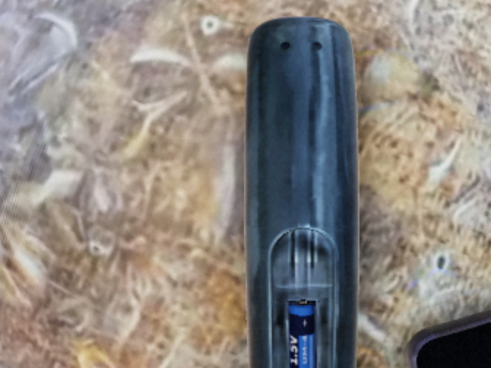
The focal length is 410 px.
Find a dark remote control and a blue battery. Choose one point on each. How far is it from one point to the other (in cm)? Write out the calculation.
Dark remote control: pixel (290, 193), depth ≈ 14.7 cm
Blue battery: pixel (297, 349), depth ≈ 14.8 cm
Difference across the image ≈ 6.1 cm
Depth difference = 14.8 − 14.7 = 0.1 cm
Straight-line distance = √(difference across the image² + depth difference²) = √(6.1² + 0.1²) = 6.1 cm
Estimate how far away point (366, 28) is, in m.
0.179
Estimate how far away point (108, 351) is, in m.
0.168
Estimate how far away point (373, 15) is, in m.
0.180
